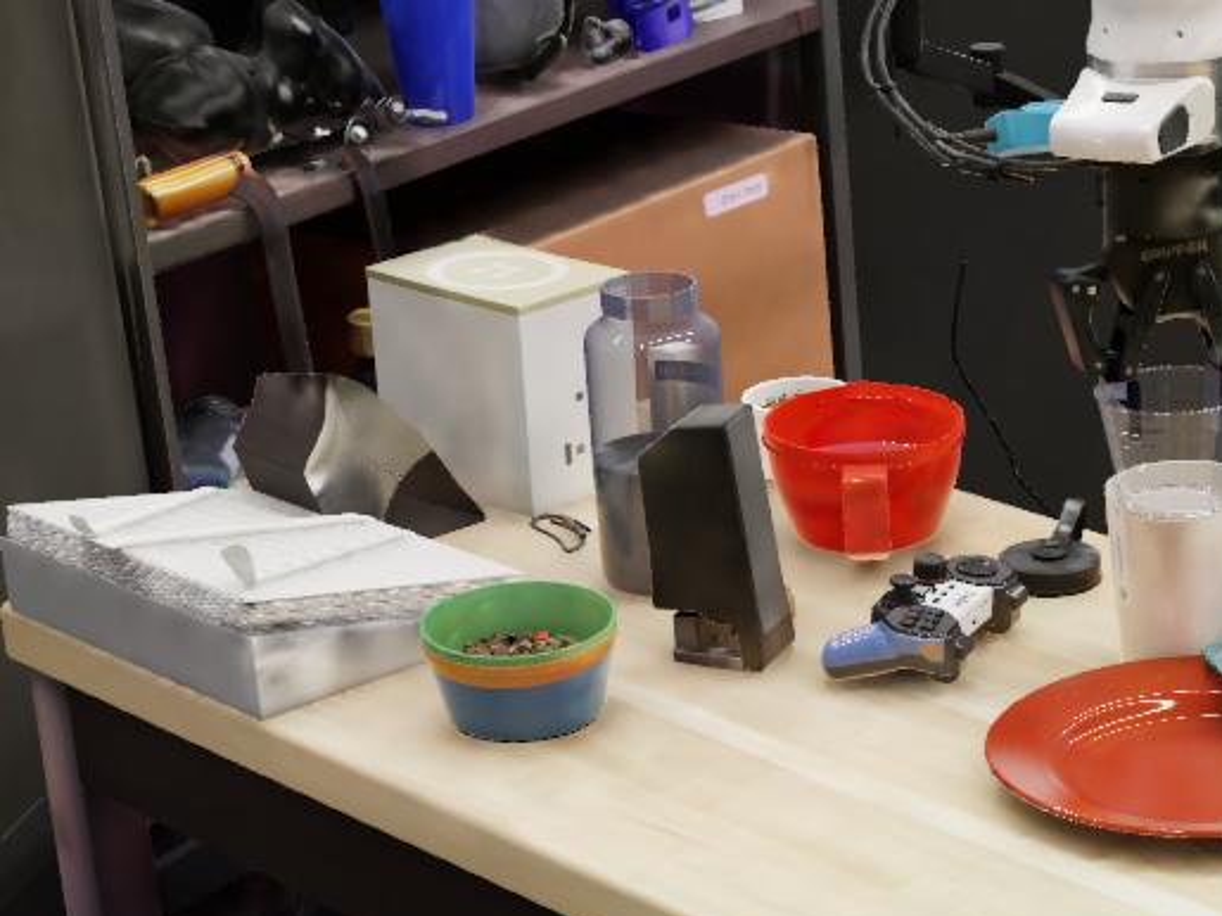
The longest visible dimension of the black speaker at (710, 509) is 0.5 feet.
